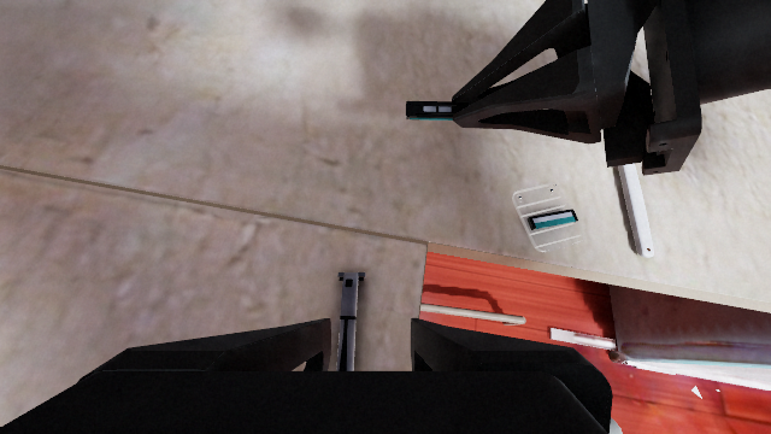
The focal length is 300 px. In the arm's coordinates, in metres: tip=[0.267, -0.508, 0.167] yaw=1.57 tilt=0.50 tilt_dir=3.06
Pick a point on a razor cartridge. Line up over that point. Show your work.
Razor cartridge: at (439, 107)
Where the gripper would land: (370, 336)
Error right in the picture: about 0.041 m
Error up in the picture: about 0.135 m
Picture right, in the arm's axes = (cos(yaw), sin(yaw)) = (cos(1.57), sin(1.57)) = (0.001, 1.000)
Picture up, in the arm's axes = (-sin(yaw), cos(yaw)) = (-1.000, 0.001)
Move = error right * picture right + error up * picture up = 0.041 * (0.001, 1.000) + 0.135 * (-1.000, 0.001) = (-0.135, 0.041) m
Target = tip + move = (0.267, -0.508) + (-0.135, 0.041) = (0.132, -0.467) m
Distance to move = sqrt((-0.135)^2 + 0.041^2) = 0.141 m
Lined up to begin with (within 0.02 m)? 0.141 >= 0.02, so no
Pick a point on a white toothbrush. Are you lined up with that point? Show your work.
White toothbrush: at (645, 232)
Where the gripper would land: (370, 336)
Error right in the picture: about 0.223 m
Error up in the picture: about 0.080 m
Picture right, in the arm's axes = (cos(yaw), sin(yaw)) = (cos(1.57), sin(1.57)) = (0.001, 1.000)
Picture up, in the arm's axes = (-sin(yaw), cos(yaw)) = (-1.000, 0.001)
Move = error right * picture right + error up * picture up = 0.223 * (0.001, 1.000) + 0.080 * (-1.000, 0.001) = (-0.080, 0.223) m
Target = tip + move = (0.267, -0.508) + (-0.080, 0.223) = (0.187, -0.285) m
Distance to move = sqrt((-0.080)^2 + 0.223^2) = 0.237 m
Lined up (within 0.02 m)? 0.237 >= 0.02, so no
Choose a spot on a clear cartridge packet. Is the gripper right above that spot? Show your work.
Clear cartridge packet: at (552, 209)
Where the gripper would land: (370, 336)
Error right in the picture: about 0.152 m
Error up in the picture: about 0.100 m
Picture right, in the arm's axes = (cos(yaw), sin(yaw)) = (cos(1.57), sin(1.57)) = (0.001, 1.000)
Picture up, in the arm's axes = (-sin(yaw), cos(yaw)) = (-1.000, 0.001)
Move = error right * picture right + error up * picture up = 0.152 * (0.001, 1.000) + 0.100 * (-1.000, 0.001) = (-0.100, 0.152) m
Target = tip + move = (0.267, -0.508) + (-0.100, 0.152) = (0.167, -0.356) m
Distance to move = sqrt((-0.100)^2 + 0.152^2) = 0.182 m
Lined up (within 0.02 m)? 0.182 >= 0.02, so no
